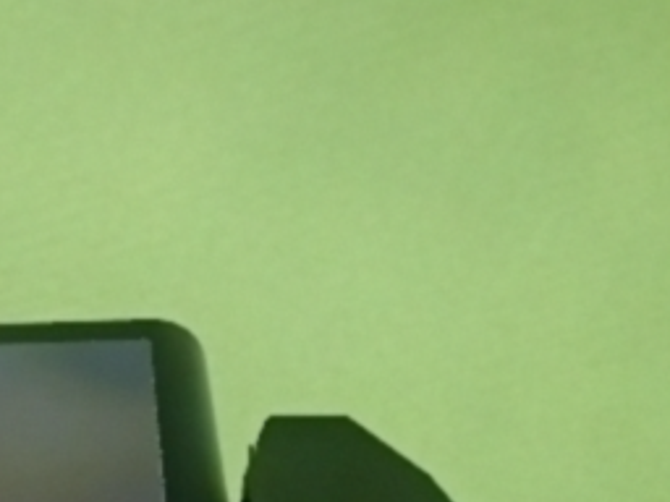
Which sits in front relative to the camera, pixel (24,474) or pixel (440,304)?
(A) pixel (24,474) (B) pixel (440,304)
A
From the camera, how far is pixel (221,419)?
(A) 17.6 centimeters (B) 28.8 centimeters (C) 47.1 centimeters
A
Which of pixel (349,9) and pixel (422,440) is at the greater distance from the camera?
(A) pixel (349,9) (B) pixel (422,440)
B
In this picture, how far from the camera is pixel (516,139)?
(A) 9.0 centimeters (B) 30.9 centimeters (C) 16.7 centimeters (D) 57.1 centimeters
C
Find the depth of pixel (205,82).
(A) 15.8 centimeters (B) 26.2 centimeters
A
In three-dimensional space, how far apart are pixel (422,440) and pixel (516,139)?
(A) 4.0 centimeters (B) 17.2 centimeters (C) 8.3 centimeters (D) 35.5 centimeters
A
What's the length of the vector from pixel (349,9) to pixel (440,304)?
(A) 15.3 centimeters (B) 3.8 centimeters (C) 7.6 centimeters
B
